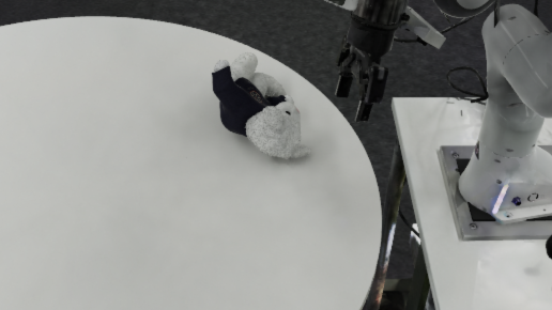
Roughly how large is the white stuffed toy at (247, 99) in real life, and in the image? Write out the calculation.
Real size ≈ 25.6 cm
Edge pixels: (216, 63), (297, 157)
Size in the image = √((297 - 216)² + (157 - 63)²) = 124 px
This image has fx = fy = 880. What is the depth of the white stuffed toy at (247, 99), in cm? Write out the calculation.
Depth = focal length · real size / size in the image = 880 · 25.6 / 124 = 181.7 cm
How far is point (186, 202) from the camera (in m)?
1.726
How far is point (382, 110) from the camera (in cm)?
313.0
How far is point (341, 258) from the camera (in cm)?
166.2
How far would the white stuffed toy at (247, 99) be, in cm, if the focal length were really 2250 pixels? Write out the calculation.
Depth = focal length · real size / size in the image = 2250 · 25.6 / 124 = 464.5 cm
